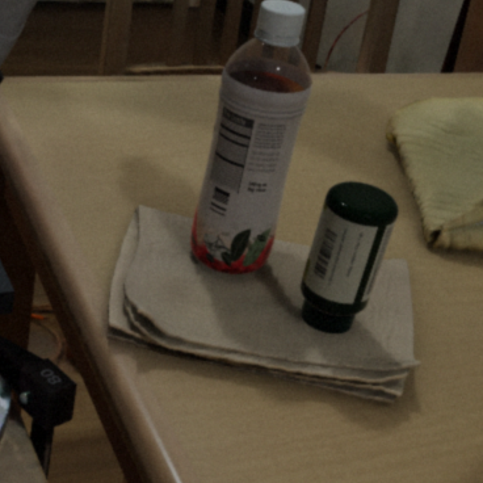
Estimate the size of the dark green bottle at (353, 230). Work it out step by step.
Real size ~ 9.5 cm
Opposite edges: (326, 313), (368, 185)
Size in pixels = sqrt((368 - 326)**2 + (313 - 185)**2) = 135 px
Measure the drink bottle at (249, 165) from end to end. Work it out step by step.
Real size ~ 17.7 cm
Opposite edges: (228, 274), (273, 45)
Size in pixels = sqrt((273 - 228)**2 + (274 - 45)**2) = 233 px
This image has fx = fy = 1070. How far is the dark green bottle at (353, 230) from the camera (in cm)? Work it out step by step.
Distance = focal length * real size / size in pixels = 1070 * 9.5 / 135 = 75.3 cm
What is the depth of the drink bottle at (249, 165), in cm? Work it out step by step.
Distance = focal length * real size / size in pixels = 1070 * 17.7 / 233 = 81.3 cm
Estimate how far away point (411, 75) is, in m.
1.243
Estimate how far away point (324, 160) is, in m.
1.033
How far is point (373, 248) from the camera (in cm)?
72.8
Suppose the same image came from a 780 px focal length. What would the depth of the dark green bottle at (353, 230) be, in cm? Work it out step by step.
Distance = focal length * real size / size in pixels = 780 * 9.5 / 135 = 54.9 cm
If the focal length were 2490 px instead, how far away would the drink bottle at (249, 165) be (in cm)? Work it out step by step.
Distance = focal length * real size / size in pixels = 2490 * 17.7 / 233 = 189.2 cm
